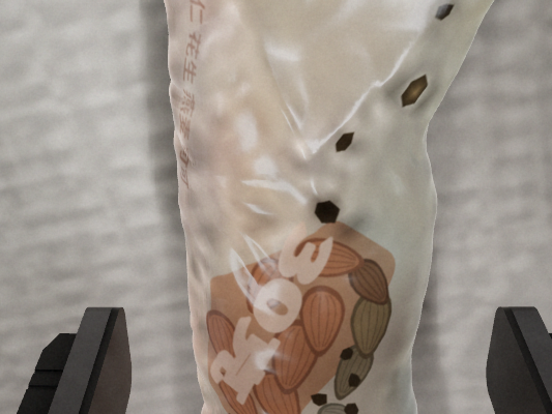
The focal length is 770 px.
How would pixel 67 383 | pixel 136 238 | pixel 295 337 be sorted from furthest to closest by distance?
pixel 136 238
pixel 295 337
pixel 67 383

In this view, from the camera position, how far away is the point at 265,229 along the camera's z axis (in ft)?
0.48

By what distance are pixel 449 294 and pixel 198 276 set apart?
0.226ft

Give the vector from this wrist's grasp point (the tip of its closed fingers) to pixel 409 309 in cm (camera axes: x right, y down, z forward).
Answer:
(2.1, -0.5, 0.3)

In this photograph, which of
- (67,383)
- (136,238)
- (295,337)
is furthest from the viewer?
(136,238)

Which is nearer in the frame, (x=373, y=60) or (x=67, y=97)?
(x=373, y=60)

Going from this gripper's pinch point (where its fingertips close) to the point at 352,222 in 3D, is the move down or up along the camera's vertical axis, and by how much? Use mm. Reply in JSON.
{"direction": "up", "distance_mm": 24}

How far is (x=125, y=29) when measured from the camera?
162 millimetres

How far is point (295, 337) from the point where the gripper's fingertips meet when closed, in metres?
0.003

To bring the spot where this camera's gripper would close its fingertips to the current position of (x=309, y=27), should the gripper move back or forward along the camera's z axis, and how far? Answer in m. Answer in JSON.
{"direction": "back", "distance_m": 0.028}

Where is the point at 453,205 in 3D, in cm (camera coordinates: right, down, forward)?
(4.2, 0.0, 18.3)

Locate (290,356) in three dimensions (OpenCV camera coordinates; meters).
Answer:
(0.003, 0.031, 0.163)

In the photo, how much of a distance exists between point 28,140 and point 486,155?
4.10 inches

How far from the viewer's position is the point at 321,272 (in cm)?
15.2

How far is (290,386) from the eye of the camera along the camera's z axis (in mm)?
166

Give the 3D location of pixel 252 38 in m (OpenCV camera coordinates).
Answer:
(-0.004, -0.029, 0.134)

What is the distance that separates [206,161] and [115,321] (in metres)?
0.04

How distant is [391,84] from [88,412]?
0.250 feet

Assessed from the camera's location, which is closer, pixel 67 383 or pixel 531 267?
pixel 67 383

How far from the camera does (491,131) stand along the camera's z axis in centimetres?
17.3

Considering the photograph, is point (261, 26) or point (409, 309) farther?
point (409, 309)

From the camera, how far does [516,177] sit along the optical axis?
179mm

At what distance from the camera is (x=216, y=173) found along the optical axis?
14.6cm

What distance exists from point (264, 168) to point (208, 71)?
0.02 m

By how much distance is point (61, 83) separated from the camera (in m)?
0.17

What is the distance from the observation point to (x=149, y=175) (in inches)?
7.07
